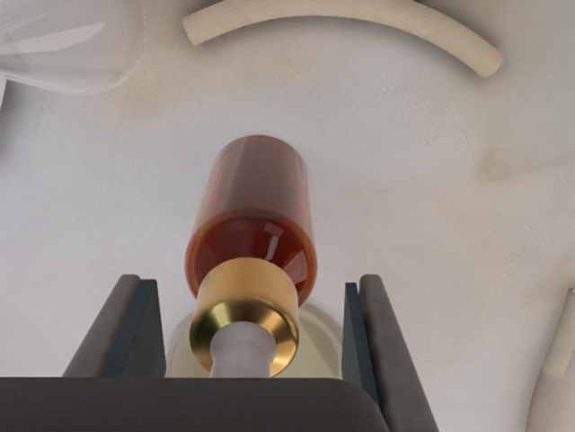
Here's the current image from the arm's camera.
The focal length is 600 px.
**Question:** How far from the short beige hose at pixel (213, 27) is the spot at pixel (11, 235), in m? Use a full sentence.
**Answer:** The 3D distance between the spot at pixel (11, 235) and the short beige hose at pixel (213, 27) comes to 0.095 metres.

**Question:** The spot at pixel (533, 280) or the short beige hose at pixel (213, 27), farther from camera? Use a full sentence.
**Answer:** Between the spot at pixel (533, 280) and the short beige hose at pixel (213, 27), the more distant from the lens is the spot at pixel (533, 280).

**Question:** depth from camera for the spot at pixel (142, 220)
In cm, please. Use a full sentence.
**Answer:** From where the picture was taken, the spot at pixel (142, 220) is about 19.0 centimetres away.

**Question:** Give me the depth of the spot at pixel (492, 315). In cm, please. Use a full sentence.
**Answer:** The distance from the camera to the spot at pixel (492, 315) is 20.6 centimetres.

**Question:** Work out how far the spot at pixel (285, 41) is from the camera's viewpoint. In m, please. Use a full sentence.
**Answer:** The depth of the spot at pixel (285, 41) is 0.166 metres.

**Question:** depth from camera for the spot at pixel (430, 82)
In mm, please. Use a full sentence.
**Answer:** The spot at pixel (430, 82) is at a depth of 171 millimetres.

